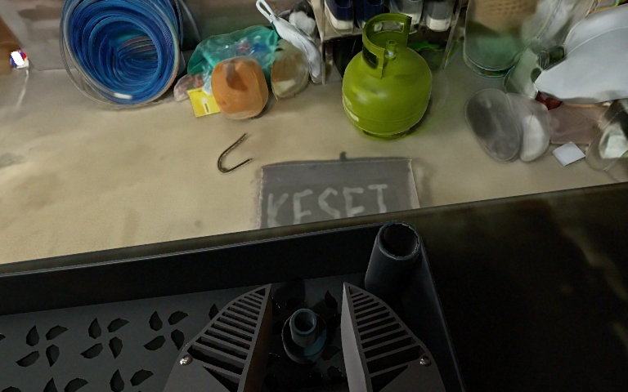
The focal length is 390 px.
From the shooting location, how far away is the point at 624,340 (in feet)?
0.60

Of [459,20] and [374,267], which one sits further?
[459,20]

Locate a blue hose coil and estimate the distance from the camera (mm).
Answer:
(114, 73), 1427 mm

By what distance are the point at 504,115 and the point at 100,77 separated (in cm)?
133.4

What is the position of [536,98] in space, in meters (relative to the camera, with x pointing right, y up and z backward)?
(0.690, 0.303, -1.210)

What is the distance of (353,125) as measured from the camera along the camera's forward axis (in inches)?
49.90

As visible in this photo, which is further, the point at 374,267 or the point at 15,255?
the point at 15,255

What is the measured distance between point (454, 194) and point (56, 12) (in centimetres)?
142.8

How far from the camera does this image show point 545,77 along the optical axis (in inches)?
44.97

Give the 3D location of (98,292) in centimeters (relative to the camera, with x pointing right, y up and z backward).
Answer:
(-9.9, -4.5, -17.9)

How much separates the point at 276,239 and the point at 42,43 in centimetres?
166.4

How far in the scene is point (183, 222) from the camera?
42.75 inches

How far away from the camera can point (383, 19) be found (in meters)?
1.08

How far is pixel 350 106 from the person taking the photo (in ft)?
3.74

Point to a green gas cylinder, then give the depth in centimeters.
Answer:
(375, 74), 105.9 centimeters

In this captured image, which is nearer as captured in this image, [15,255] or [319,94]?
[15,255]

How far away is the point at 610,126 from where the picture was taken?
1.05m

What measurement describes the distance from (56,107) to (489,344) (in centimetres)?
159.6

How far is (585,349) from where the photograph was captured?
0.18 metres
